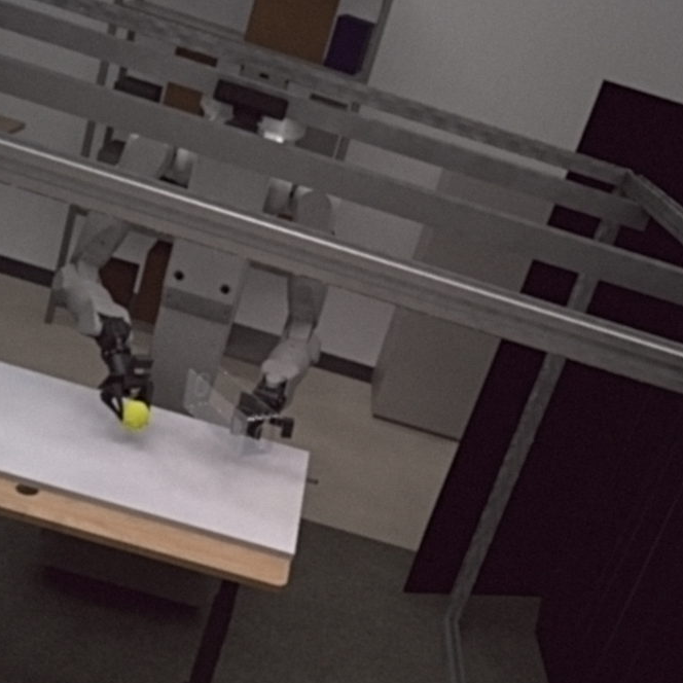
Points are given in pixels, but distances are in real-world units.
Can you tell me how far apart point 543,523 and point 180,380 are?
141.4 cm

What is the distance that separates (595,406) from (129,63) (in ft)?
5.900

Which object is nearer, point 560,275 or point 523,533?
point 560,275

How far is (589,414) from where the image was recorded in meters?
3.469

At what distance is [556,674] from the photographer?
3.220m

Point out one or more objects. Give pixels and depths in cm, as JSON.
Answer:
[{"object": "clear plastic bin", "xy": [211, 400], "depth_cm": 231.1}]

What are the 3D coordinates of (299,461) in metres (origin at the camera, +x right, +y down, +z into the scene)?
(-0.101, 0.289, 2.601)

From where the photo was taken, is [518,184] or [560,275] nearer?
[518,184]

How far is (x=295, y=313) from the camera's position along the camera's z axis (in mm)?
2929

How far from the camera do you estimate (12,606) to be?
2.843 m

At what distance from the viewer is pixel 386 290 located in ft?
4.049

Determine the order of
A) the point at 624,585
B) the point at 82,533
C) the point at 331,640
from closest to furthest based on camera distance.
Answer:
1. the point at 82,533
2. the point at 624,585
3. the point at 331,640

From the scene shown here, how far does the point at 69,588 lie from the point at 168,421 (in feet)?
2.374

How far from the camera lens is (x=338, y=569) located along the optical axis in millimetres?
3516

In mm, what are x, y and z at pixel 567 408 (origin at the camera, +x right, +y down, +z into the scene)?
(714, 214, 3426)

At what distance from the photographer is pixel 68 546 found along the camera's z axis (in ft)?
9.594

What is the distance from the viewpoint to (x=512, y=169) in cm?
265.0

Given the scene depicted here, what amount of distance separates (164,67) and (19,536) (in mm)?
1436
